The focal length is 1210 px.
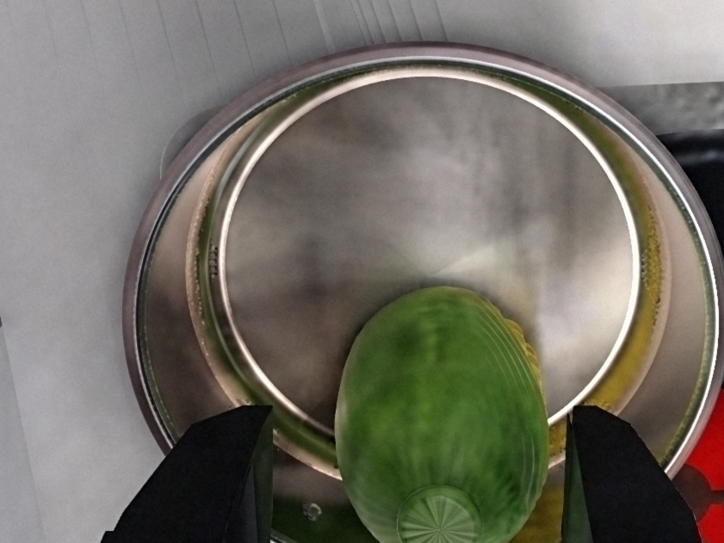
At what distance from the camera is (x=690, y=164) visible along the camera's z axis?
0.209 metres

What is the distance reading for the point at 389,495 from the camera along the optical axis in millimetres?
185

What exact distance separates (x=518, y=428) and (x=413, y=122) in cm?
5.6

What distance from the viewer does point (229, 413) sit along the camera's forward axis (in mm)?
183

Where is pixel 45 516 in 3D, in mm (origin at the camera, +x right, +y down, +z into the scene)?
(-65, 50, 253)

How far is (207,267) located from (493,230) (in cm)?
5.2

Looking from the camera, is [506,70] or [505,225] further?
[505,225]

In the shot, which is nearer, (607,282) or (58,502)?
(607,282)

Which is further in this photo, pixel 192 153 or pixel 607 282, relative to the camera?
pixel 607 282

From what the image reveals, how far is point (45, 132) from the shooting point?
221mm

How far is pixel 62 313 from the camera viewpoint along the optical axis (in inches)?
9.24

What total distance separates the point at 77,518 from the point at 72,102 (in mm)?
88

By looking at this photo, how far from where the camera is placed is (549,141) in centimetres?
20.9

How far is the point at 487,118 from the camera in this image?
208 millimetres

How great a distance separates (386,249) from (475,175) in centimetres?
2.1

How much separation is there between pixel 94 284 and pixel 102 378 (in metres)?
0.020

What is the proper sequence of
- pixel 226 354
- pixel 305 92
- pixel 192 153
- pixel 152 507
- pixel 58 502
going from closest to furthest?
pixel 152 507
pixel 192 153
pixel 305 92
pixel 226 354
pixel 58 502

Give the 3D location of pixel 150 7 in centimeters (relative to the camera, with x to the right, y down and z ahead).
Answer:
(-3.6, -4.5, 21.0)

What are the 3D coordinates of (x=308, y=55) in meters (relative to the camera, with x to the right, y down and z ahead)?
(-0.009, -0.037, 0.211)

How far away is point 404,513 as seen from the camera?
0.593ft

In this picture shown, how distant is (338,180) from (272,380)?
42 mm

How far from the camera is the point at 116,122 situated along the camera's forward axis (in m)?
0.219

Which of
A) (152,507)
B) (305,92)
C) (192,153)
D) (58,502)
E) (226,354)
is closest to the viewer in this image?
(152,507)
